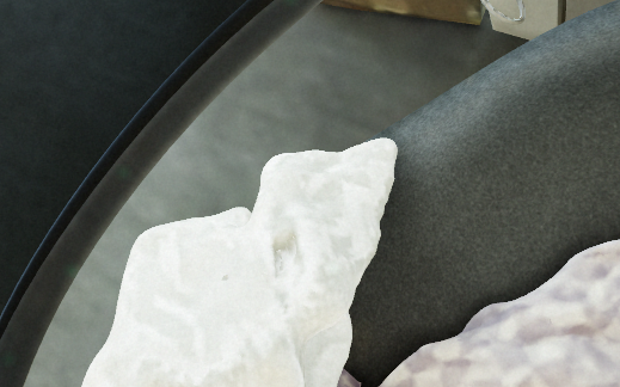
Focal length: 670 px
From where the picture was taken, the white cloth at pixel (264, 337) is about 11.8 inches away.
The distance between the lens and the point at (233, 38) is 9.5 inches.
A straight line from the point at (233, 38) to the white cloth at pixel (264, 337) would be 5.2 inches long.
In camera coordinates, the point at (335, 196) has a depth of 14.2 inches.
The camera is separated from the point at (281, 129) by 47.8 inches.
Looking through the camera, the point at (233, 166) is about 48.8 inches away.
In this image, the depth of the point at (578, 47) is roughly 14.1 inches.
